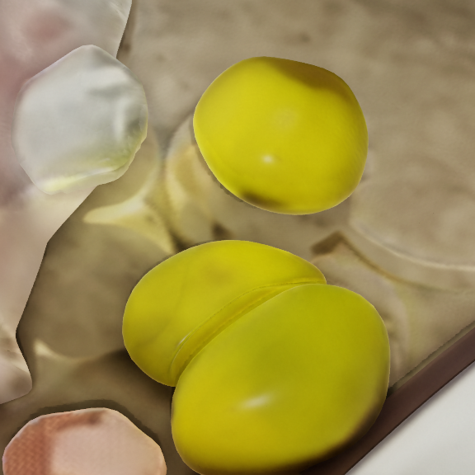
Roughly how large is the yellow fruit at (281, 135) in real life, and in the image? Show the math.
True span ≈ 4.7 cm
Edges: (192, 118), (367, 153)
Span in the image = √((367 - 192)² + (153 - 118)²) = 178 px
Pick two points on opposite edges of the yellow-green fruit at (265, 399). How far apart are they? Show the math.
True span ≈ 6.1 cm
Edges: (178, 452), (385, 327)
Span in the image = √((385 - 178)² + (452 - 327)²) = 242 px
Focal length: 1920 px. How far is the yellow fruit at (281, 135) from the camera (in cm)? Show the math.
Depth = focal length × true span / span in the image = 1920 × 4.7 / 178 = 50.7 cm
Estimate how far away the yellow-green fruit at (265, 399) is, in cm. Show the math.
Depth = focal length × true span / span in the image = 1920 × 6.1 / 242 = 48.4 cm
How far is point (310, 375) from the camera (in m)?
0.446
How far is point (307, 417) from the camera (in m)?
0.446
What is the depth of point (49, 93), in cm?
50.4
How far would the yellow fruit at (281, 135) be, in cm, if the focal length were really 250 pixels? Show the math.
Depth = focal length × true span / span in the image = 250 × 4.7 / 178 = 6.6 cm
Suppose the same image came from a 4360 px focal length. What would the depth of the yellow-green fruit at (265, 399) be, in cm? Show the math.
Depth = focal length × true span / span in the image = 4360 × 6.1 / 242 = 109.9 cm
